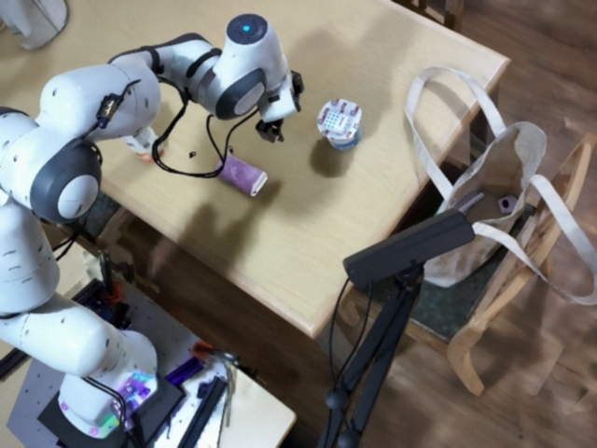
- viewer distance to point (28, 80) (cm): 205
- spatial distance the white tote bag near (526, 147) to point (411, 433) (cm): 95
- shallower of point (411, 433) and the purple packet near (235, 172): purple packet near (235, 172)
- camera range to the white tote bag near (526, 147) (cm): 176
